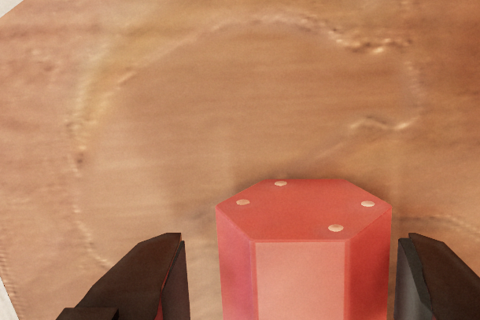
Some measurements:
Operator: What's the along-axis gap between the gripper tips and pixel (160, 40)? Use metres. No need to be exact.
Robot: 0.02
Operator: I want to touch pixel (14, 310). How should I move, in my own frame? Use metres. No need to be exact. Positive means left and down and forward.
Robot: +0.08, +0.02, +0.02
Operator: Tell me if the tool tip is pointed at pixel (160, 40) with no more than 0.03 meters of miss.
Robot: No
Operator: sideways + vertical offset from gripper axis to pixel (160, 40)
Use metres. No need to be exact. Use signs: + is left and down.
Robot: +0.03, -0.06
